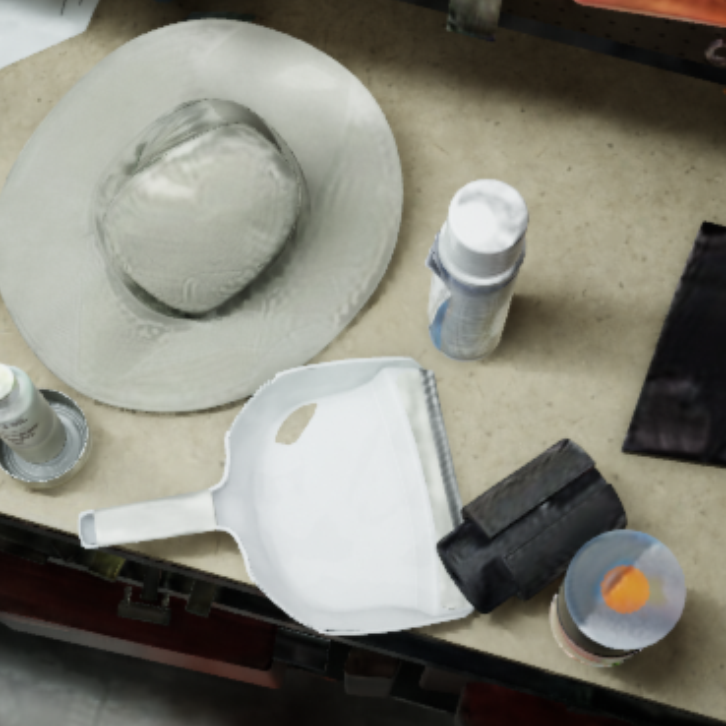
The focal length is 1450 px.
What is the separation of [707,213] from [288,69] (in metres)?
0.429

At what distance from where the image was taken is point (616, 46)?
150.9 centimetres

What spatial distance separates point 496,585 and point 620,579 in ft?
0.364

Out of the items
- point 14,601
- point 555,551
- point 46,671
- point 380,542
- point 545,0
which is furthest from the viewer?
point 46,671

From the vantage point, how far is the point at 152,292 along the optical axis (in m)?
1.300

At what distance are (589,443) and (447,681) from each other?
2.060ft

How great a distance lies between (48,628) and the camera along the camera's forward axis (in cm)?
185.5

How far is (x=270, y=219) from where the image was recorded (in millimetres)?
1272

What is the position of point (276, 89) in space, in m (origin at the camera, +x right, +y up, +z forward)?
(-0.080, 0.254, 1.348)

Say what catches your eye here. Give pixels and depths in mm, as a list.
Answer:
- white dustpan [366,435]: 1335 mm
- sun hat [231,272]: 1295 mm

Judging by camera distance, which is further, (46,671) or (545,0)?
(46,671)

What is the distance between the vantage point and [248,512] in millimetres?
1294

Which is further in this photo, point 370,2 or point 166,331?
point 370,2

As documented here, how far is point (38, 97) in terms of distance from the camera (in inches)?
56.76

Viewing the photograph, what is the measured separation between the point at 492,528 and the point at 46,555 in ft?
1.606

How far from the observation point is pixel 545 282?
4.542 feet

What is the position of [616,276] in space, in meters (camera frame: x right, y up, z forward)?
(0.243, 0.083, 1.387)

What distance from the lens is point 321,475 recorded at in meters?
1.324
